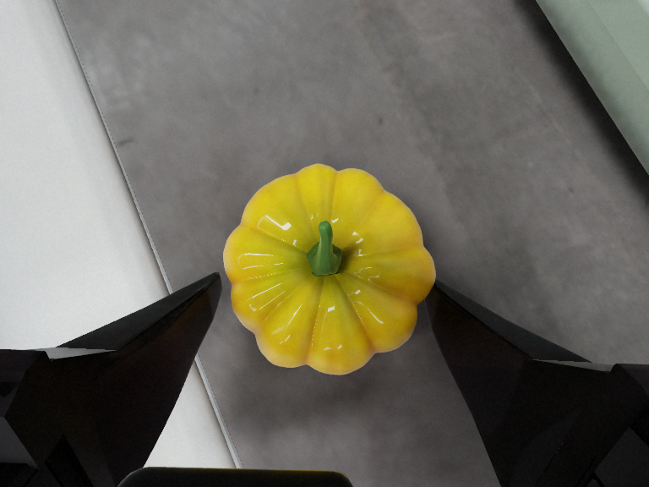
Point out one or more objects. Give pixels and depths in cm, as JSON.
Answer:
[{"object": "yellow pumpkin", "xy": [304, 299], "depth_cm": 9.1}]

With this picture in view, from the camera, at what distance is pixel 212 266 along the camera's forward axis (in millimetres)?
147

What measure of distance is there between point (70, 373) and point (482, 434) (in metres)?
0.114

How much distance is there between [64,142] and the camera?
154mm

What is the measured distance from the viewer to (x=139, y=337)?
8.0cm

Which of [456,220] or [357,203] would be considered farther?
[456,220]

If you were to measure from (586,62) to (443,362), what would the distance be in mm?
167

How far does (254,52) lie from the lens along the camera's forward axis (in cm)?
16.8

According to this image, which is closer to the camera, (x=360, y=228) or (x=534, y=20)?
(x=360, y=228)

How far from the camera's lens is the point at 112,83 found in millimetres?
163

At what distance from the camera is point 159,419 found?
0.089 meters

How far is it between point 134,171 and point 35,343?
0.096 m

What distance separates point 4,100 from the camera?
15.6 centimetres

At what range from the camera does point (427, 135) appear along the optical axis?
6.36 inches

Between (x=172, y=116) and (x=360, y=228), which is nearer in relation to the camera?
(x=360, y=228)

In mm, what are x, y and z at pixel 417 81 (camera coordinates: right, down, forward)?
(55, -95, 167)

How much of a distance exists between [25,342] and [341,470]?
16.1 centimetres

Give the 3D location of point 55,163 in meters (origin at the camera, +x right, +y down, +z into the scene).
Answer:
(-0.143, -0.043, 0.152)
